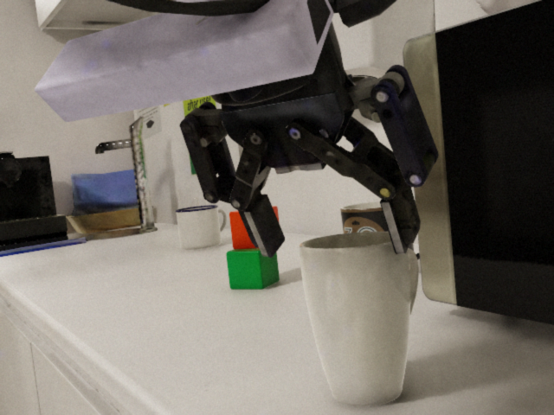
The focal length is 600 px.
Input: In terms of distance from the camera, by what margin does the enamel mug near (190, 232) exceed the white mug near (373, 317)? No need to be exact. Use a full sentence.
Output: Relative to the white mug near (373, 317), the enamel mug near (190, 232) is further back by 85 cm.
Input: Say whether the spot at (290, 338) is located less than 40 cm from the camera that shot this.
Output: no
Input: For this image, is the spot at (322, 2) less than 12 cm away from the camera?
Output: no
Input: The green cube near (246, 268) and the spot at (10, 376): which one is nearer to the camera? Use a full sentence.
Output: Of the spot at (10, 376) and the green cube near (246, 268), the one nearer the lens is the green cube near (246, 268).
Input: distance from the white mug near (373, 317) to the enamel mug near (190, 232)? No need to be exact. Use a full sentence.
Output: distance from the white mug near (373, 317) to the enamel mug near (190, 232) is roughly 88 cm
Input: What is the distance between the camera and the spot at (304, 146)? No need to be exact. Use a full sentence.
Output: The picture puts the spot at (304, 146) at a depth of 32 cm.
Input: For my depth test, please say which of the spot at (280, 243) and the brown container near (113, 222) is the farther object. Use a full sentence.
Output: Between the spot at (280, 243) and the brown container near (113, 222), the greater distance from the camera belongs to the brown container near (113, 222).
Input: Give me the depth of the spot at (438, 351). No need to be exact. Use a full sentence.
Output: From the lens, the spot at (438, 351) is about 47 cm away.
